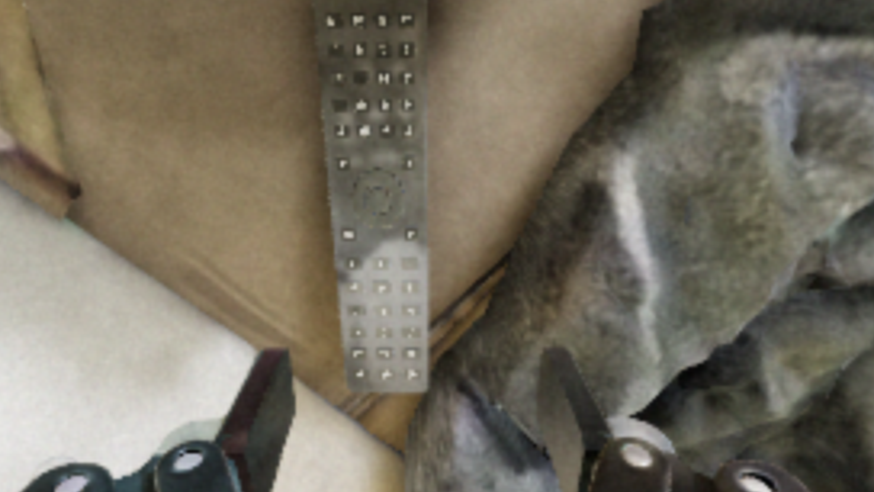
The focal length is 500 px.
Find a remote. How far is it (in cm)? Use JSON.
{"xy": [364, 30], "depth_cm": 19.3}
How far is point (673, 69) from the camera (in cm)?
20.2
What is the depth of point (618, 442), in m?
0.094
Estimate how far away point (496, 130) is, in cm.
23.6
